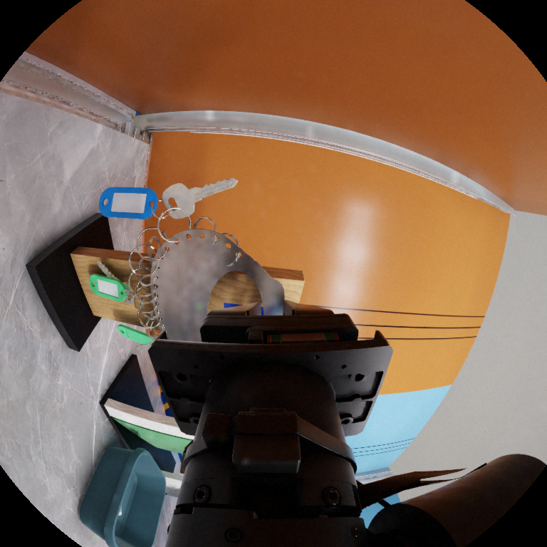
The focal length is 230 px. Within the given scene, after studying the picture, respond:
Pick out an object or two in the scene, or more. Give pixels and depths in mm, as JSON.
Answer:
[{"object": "grey keyring", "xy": [186, 296], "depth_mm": 175}, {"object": "key", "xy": [103, 288], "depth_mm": 179}, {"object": "teal tub", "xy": [122, 473], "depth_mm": 186}]

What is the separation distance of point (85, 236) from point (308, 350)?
0.266m

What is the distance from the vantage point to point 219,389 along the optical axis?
75mm

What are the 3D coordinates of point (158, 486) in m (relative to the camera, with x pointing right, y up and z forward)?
(-0.243, -0.451, 0.292)

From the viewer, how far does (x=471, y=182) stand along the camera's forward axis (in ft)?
1.209

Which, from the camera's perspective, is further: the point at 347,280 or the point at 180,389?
the point at 347,280

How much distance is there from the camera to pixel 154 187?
0.392m

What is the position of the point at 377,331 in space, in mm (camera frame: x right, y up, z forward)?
(45, -25, 91)

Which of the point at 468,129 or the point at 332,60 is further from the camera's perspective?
the point at 468,129

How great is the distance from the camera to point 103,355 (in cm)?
27.1

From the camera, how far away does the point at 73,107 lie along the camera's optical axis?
164 mm

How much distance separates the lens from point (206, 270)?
0.533ft

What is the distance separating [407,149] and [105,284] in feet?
1.697

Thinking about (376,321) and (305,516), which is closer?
(305,516)

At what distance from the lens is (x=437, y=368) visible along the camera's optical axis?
21.93 inches

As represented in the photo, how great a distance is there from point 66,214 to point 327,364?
0.290m

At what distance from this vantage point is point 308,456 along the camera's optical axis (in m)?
0.045

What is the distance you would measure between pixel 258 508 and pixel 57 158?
11.91 inches
